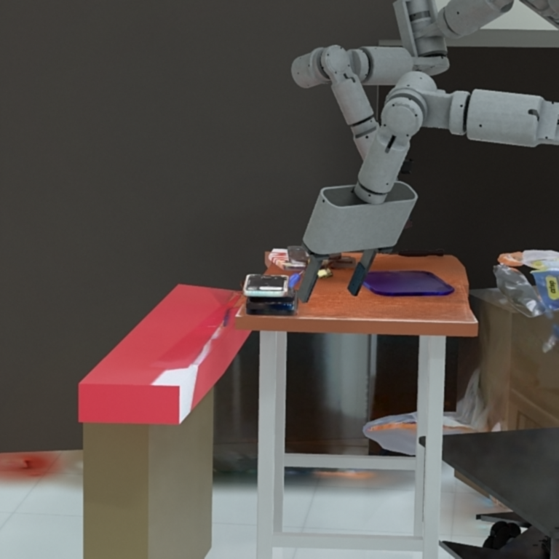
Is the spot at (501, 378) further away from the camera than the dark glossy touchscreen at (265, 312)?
yep
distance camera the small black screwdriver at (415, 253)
~3.81 meters
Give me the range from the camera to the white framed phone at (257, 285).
~3.32 meters
